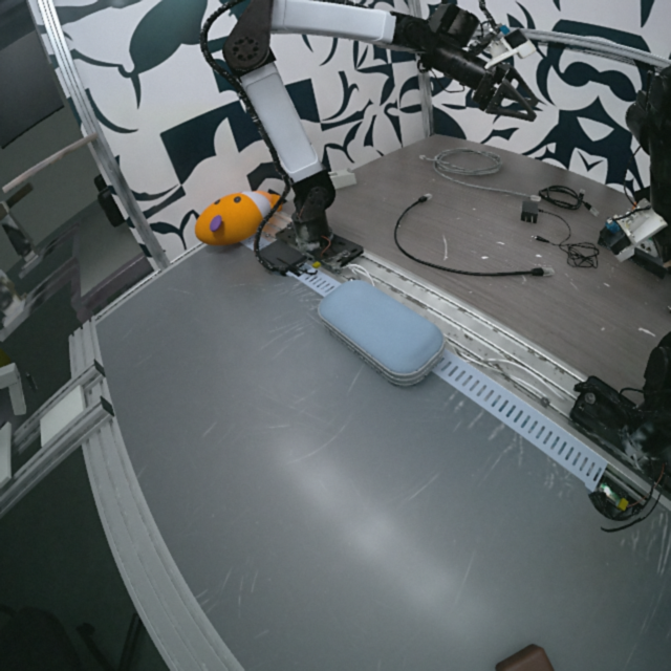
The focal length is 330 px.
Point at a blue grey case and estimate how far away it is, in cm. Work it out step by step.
Position in the image: (372, 331)
Endpoints: (359, 356), (402, 304)
Size in pixels = sqrt((402 - 359)^2 + (356 - 304)^2) = 67 px
Real size ≈ 8.7 cm
Distance from the camera = focal length * real size / size in pixels = 330 * 8.7 / 67 = 42.9 cm
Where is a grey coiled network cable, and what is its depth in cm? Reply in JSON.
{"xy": [481, 152], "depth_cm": 83.8}
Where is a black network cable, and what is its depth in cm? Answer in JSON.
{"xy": [424, 197], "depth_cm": 67.5}
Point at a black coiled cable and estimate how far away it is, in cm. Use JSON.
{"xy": [582, 193], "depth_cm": 60.7}
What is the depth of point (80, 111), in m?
0.400
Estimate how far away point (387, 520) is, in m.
0.293
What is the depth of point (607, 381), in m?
0.329
